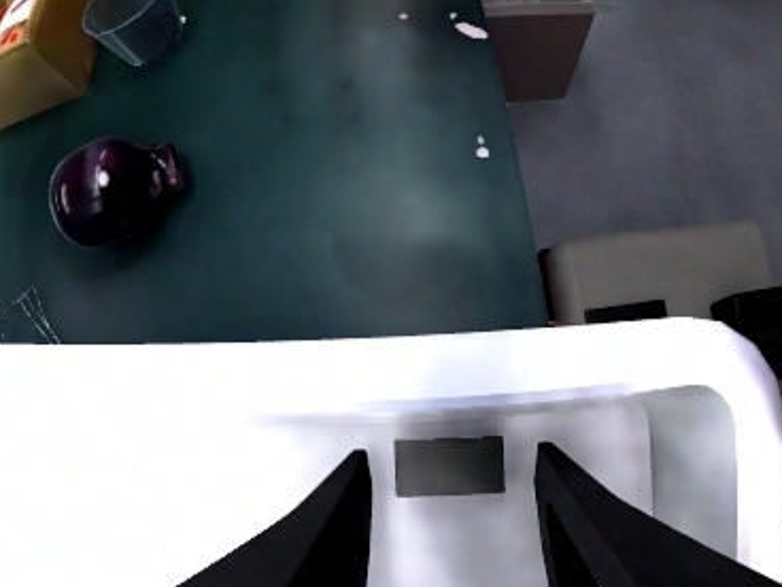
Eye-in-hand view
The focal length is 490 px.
Prompt: Of the two, the dark grey rectangular block seen at (440,466) and the clear plastic cup seen at (137,22), which is closest to the camera?
Response: The nearer one is the dark grey rectangular block.

Prompt: What's the span of the dark grey rectangular block seen at (440,466) along its longest direction?
Response: Looks like 0.028 metres.

